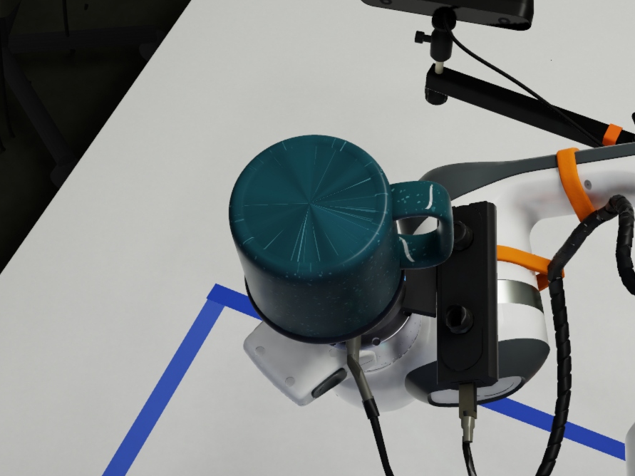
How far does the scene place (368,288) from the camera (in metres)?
1.013

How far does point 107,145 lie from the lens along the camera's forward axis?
211.5 cm

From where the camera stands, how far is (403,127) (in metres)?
2.141

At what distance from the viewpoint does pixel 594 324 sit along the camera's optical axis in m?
1.958

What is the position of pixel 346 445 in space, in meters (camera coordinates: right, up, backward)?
(0.032, -0.223, -1.855)

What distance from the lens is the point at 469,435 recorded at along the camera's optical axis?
117.2cm

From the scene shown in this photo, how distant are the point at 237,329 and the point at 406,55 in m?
0.480

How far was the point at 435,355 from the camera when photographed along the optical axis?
127.5 cm

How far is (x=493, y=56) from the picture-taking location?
2219mm

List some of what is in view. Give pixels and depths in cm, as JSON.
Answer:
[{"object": "dark teal mug", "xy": [299, 223], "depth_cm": 99.4}]

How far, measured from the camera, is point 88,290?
197.9 centimetres

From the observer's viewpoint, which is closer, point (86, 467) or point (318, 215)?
point (318, 215)

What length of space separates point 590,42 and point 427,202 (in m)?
1.298

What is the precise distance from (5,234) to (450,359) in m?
1.891

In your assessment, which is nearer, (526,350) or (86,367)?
(526,350)

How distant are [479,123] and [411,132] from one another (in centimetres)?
8.8

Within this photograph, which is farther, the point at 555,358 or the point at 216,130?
the point at 216,130

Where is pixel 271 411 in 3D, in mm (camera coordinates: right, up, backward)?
(-50, -190, -1881)
